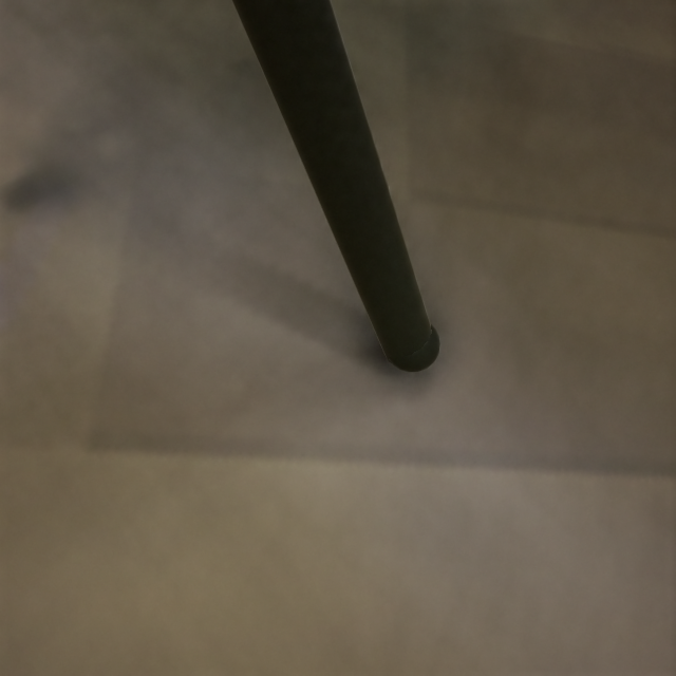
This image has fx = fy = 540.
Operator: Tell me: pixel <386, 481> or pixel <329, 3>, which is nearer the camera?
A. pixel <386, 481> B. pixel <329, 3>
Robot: B
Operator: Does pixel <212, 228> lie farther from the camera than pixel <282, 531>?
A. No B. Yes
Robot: B
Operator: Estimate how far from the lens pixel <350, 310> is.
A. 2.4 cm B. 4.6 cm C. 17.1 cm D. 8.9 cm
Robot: C
